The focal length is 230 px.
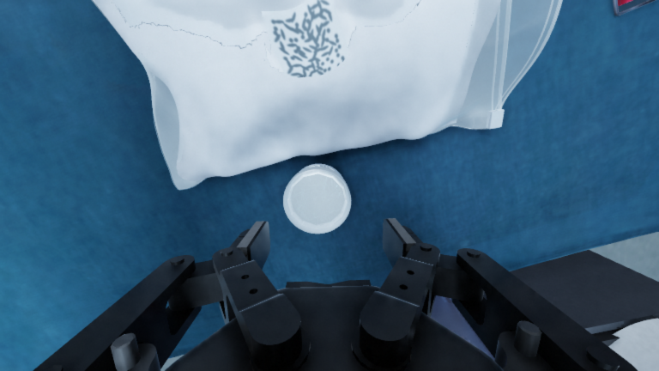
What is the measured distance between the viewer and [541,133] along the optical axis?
0.691ft

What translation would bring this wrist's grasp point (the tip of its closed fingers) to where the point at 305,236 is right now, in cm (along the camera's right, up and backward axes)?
(-2.2, -2.0, -8.0)

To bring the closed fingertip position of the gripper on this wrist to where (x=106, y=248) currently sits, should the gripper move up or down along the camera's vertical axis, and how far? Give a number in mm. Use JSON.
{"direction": "down", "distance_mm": 33}

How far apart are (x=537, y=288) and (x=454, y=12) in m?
0.389

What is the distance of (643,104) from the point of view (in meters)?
0.206

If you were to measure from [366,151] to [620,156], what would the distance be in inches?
9.34

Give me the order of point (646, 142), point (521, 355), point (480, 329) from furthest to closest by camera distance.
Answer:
point (646, 142) → point (480, 329) → point (521, 355)

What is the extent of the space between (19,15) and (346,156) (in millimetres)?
286

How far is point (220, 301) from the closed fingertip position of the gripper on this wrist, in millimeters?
71

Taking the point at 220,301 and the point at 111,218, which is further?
the point at 111,218

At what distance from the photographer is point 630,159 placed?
217 millimetres

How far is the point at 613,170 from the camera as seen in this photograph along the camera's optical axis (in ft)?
0.720

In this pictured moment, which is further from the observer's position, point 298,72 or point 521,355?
point 298,72

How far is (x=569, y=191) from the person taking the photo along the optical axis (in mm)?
224

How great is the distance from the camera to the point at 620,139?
213 millimetres

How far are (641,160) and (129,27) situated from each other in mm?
412

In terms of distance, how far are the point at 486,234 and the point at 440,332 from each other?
0.214m

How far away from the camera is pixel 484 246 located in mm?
237

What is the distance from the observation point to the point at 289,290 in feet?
0.264

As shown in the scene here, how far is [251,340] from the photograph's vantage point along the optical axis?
0.174ft

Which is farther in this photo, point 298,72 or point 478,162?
point 478,162

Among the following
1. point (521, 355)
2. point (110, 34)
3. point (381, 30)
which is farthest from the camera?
point (110, 34)

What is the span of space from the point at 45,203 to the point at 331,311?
312 millimetres

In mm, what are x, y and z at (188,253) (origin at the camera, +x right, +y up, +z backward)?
(-143, -69, -236)

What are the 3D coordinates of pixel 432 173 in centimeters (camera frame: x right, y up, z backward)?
(9.7, 1.1, -21.9)

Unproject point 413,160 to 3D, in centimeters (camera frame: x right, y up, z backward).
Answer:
(7.8, 2.3, -21.5)

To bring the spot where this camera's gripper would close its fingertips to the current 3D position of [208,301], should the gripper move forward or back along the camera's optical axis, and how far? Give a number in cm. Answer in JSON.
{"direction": "back", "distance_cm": 5.3}
